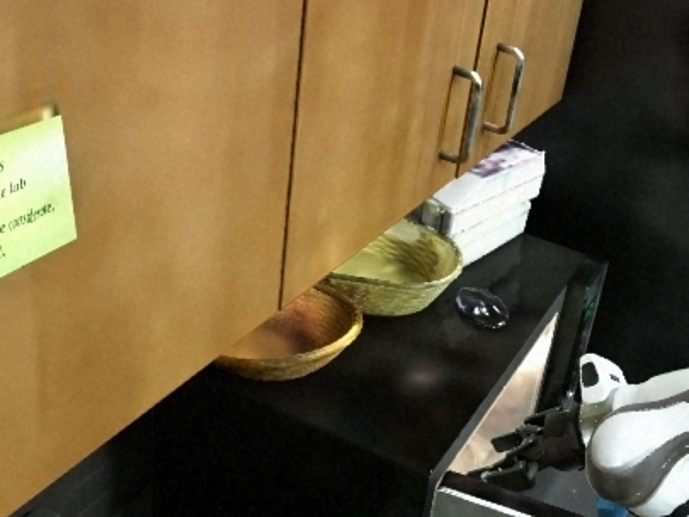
Q: what is distance of the sticky note @ (28, 186) to the camera
Answer in a sentence.
A: In camera coordinates, the sticky note @ (28, 186) has a depth of 54.0cm.
Q: Nearer to camera: the spot at pixel (560, 488), or the spot at pixel (288, 359)? Answer in a sentence.
A: Of the spot at pixel (560, 488) and the spot at pixel (288, 359), the one in front from the camera's view is the spot at pixel (288, 359).
Q: The spot at pixel (38, 179) and the sticky note @ (28, 186): distance? Answer in a sentence.
A: The straight-line distance between the spot at pixel (38, 179) and the sticky note @ (28, 186) is 0.7cm.
Q: Tell me the distance from the viewpoint to the spot at pixel (38, 179). Answer in a sentence.
A: The spot at pixel (38, 179) appears at a camera distance of 54.4cm.
Q: Tell me the distance from the viewpoint to the spot at pixel (667, 414). Answer in a sentence.
A: The distance between the lens and the spot at pixel (667, 414) is 94.4cm.
Q: Find the depth of the spot at pixel (460, 281). Answer in a sentence.
A: The estimated depth of the spot at pixel (460, 281) from the camera is 128.8cm.
Q: ok so the spot at pixel (157, 255) and the spot at pixel (244, 286), which one is further away from the camera in this shot
Answer in a sentence.
A: Given the spot at pixel (157, 255) and the spot at pixel (244, 286), the farther one from the lens is the spot at pixel (244, 286).
